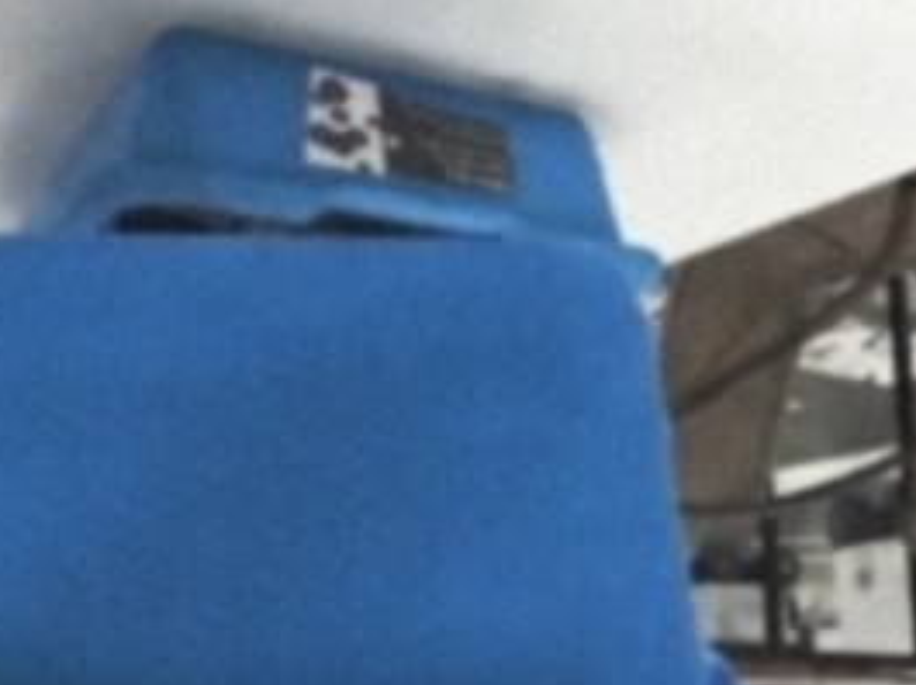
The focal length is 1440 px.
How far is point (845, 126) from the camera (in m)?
0.638
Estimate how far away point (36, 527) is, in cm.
18.6
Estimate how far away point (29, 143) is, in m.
0.644
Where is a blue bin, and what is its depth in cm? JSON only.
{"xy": [326, 129], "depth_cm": 54.2}
